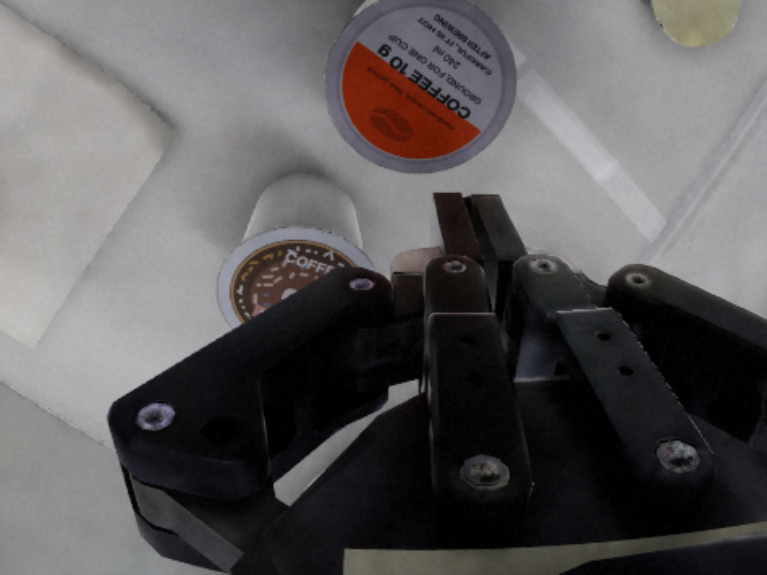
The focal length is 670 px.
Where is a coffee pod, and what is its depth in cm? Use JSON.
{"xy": [390, 91], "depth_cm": 17.1}
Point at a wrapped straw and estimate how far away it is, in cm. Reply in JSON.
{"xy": [754, 115], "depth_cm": 22.3}
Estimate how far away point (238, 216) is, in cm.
24.2
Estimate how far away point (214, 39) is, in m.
0.21
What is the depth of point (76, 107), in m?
0.22
